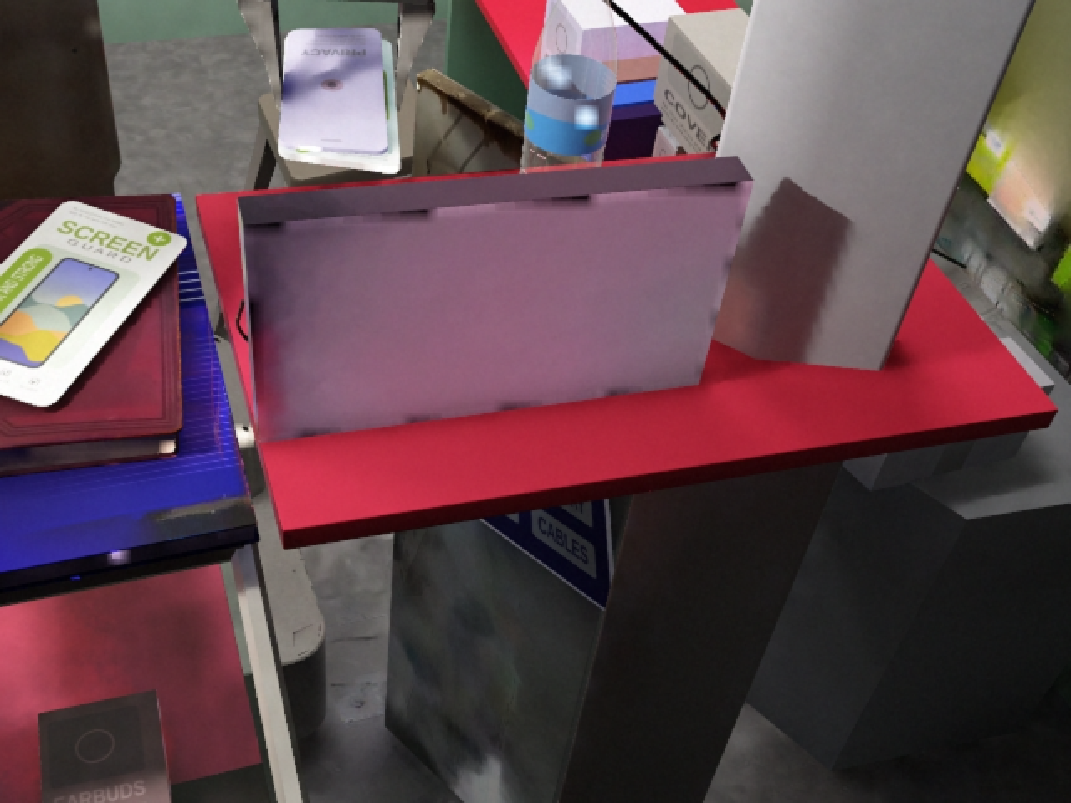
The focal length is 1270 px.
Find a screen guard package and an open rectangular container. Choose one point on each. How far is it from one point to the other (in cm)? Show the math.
Screen guard package: at (76, 270), depth: about 74.8 cm
Open rectangular container: at (486, 270), depth: about 67.6 cm
Offset across the image: about 24.5 cm
Depth offset = 74.8 - 67.6 = 7.2 cm
Distance = sqrt(offset across the image^2 + depth offset^2) = sqrt(24.5^2 + 7.2^2) = 25.5 cm
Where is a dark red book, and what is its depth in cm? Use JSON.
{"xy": [139, 382], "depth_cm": 69.9}
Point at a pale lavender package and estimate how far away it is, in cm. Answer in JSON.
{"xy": [348, 61], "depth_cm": 85.7}
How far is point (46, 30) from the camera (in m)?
1.020
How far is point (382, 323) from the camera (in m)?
0.682
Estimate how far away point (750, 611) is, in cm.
101.7
